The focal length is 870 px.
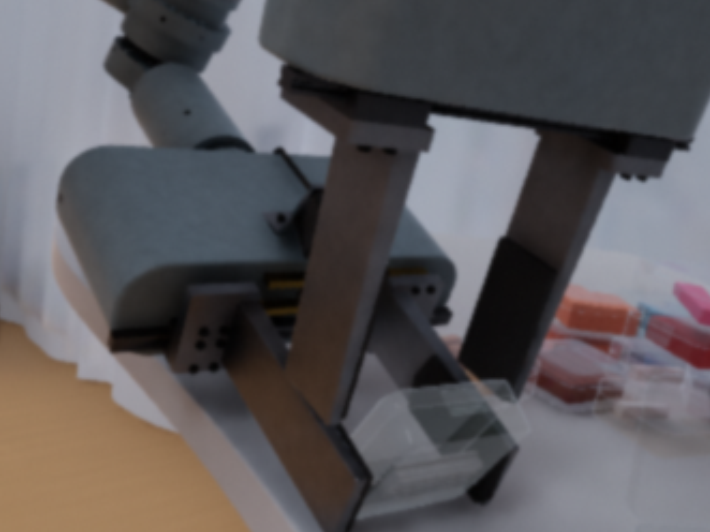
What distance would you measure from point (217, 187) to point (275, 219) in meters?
0.03

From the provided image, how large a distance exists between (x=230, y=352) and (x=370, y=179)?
0.393 ft

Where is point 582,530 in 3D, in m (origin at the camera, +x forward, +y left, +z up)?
(0.314, -0.084, -0.097)

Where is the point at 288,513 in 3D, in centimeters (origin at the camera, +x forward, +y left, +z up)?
(29.3, 2.2, -8.4)

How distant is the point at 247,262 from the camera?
332 millimetres

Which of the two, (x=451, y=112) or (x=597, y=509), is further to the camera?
(x=597, y=509)

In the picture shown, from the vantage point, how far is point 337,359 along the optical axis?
0.25 meters

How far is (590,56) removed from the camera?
0.772ft

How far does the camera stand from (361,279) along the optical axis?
9.52 inches

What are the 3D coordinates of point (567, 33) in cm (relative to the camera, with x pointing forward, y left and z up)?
(22.7, -5.6, 6.1)

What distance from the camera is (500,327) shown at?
11.95 inches

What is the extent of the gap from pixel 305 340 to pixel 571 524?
0.13 m

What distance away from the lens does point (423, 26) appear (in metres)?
0.20

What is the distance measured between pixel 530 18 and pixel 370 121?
0.162 ft

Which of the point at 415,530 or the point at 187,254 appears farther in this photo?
the point at 187,254

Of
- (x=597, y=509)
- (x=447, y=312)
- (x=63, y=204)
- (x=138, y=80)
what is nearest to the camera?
(x=597, y=509)

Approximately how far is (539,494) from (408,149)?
0.576ft

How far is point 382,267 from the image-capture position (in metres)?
0.24

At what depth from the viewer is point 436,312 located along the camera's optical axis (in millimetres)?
399

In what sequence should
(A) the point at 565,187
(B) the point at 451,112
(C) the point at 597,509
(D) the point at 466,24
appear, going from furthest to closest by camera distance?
(C) the point at 597,509 → (A) the point at 565,187 → (B) the point at 451,112 → (D) the point at 466,24

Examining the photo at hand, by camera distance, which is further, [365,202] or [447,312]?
[447,312]

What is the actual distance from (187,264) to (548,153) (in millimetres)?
135

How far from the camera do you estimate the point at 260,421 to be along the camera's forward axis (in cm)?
31.2
